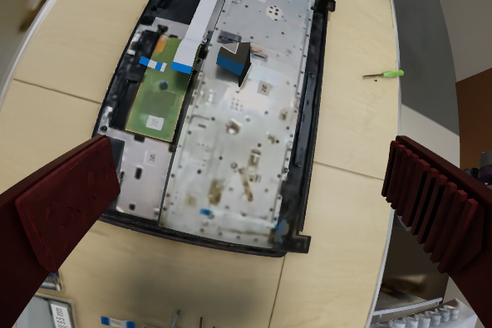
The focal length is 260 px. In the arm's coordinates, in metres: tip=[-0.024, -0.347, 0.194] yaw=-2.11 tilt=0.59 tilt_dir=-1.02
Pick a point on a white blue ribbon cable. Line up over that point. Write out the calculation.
White blue ribbon cable: at (130, 325)
Spot straight below the gripper: (200, 182)
Offset right in the picture: about -0.084 m
Offset up in the picture: about -0.168 m
Picture right, in the arm's axes = (cos(yaw), sin(yaw)) = (cos(-2.11), sin(-2.11)) = (-0.513, -0.858)
Picture up, in the arm's axes = (-sin(yaw), cos(yaw)) = (0.858, -0.513)
Move = offset right * picture right + offset up * picture up = -0.084 * (-0.513, -0.858) + (-0.168) * (0.858, -0.513) = (-0.101, 0.158) m
Goal = tip + move = (-0.024, -0.347) + (-0.101, 0.158) = (-0.125, -0.189) m
Distance to move = sqrt((-0.101)^2 + 0.158^2) = 0.188 m
Already lined up (within 0.02 m)? 0.188 >= 0.02, so no
